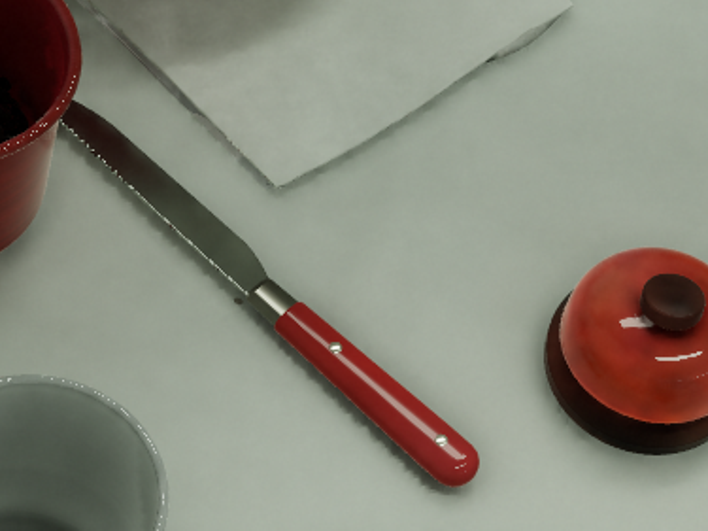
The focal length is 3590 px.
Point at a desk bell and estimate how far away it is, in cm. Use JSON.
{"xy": [678, 384], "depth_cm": 121.4}
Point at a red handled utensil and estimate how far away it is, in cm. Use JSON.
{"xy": [455, 471], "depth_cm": 120.7}
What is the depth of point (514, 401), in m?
1.239
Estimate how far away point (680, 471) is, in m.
1.235
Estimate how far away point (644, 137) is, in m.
1.311
